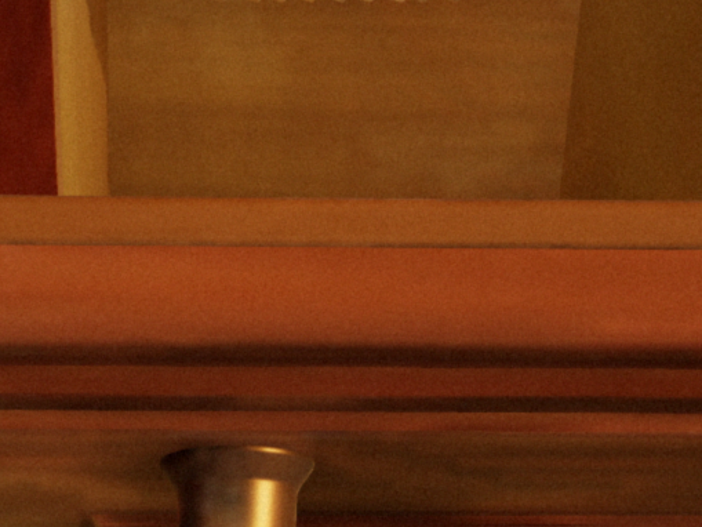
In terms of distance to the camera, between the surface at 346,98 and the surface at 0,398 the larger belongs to the surface at 346,98.
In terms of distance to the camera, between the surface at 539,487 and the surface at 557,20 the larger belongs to the surface at 557,20.
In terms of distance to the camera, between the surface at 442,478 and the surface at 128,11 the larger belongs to the surface at 128,11.
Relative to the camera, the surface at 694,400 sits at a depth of 15.0 centimeters.
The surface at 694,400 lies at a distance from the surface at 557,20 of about 71.6 centimeters.
